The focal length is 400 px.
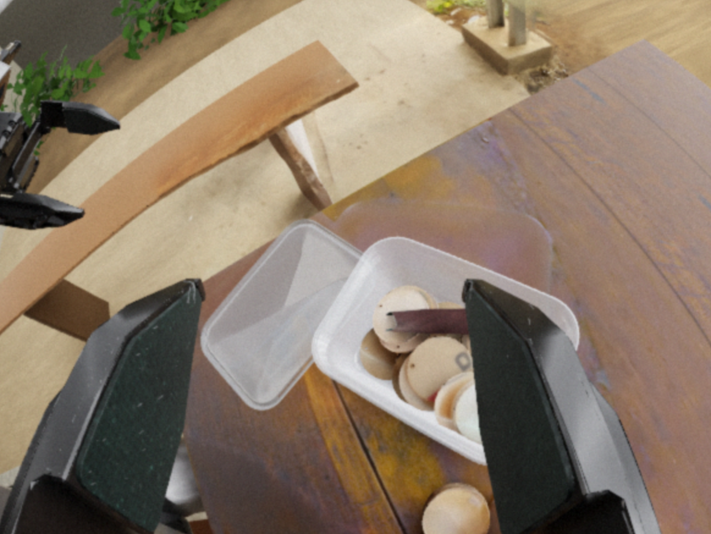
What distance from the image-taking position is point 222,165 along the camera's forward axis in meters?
1.66

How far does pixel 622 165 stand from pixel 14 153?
532mm

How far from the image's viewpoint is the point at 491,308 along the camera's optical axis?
0.229 feet

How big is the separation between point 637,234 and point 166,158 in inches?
44.34

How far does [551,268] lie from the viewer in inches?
12.20

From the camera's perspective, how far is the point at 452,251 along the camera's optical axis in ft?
1.14

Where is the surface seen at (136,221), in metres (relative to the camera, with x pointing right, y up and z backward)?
(-1.064, 0.210, -1.718)

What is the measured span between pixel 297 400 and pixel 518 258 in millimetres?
227

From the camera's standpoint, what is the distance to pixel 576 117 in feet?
1.18

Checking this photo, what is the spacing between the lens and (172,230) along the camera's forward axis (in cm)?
159.4

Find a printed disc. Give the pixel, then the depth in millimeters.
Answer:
[428, 364], 282 millimeters

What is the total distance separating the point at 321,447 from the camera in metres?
0.31

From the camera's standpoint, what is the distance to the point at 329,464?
0.30m

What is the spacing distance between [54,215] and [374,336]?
0.27m

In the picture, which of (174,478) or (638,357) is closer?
(638,357)

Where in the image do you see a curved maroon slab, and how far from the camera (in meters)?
(430, 323), 0.293 meters

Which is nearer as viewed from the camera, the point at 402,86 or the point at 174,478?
the point at 174,478

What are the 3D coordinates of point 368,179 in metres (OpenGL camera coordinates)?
(0.045, 0.308, -1.369)

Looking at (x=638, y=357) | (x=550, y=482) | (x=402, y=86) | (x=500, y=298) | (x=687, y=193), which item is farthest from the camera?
(x=402, y=86)
